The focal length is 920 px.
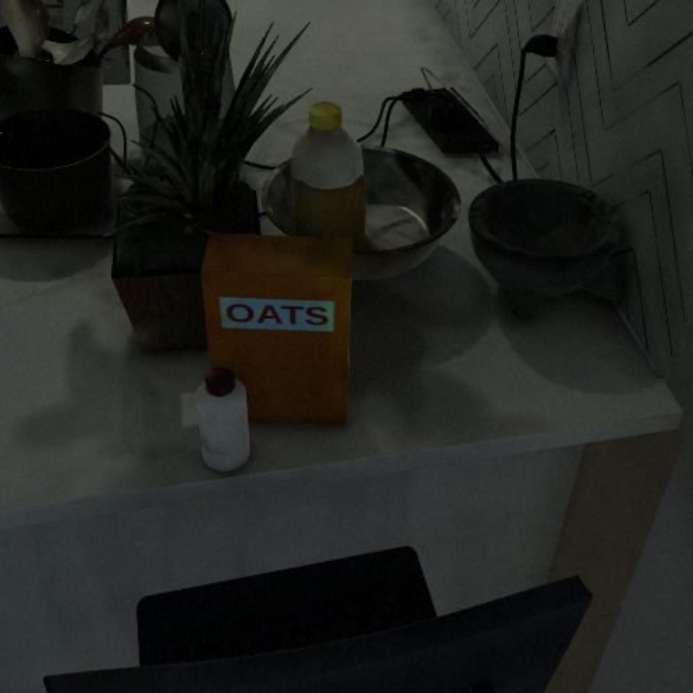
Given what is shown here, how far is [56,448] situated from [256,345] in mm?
249

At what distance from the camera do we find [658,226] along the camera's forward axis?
110.1 centimetres

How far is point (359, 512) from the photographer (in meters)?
1.401

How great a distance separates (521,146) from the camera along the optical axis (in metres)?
1.543

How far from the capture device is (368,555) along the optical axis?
48.73 inches

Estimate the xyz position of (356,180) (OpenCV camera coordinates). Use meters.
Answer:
(0.014, -0.201, 1.110)

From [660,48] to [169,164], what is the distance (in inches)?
22.93

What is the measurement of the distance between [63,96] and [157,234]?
501 mm

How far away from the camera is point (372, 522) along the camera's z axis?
1424 millimetres

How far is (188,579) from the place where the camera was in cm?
142.2

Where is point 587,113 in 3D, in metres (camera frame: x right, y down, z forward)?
(0.341, -0.329, 1.266)

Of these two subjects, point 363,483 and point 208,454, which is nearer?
point 208,454

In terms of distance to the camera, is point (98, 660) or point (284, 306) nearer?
point (284, 306)

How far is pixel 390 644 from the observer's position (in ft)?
2.655

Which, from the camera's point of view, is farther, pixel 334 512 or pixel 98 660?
pixel 98 660

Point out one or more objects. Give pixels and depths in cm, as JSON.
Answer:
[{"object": "dark bowl", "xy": [544, 224], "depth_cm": 126.6}, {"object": "small pot", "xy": [53, 148], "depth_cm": 139.7}, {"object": "orange carton", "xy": [285, 287], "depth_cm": 93.3}, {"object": "potted plant", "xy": [174, 308], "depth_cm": 109.4}]

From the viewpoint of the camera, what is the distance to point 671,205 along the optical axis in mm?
1065

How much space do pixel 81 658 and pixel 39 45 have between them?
0.930 m
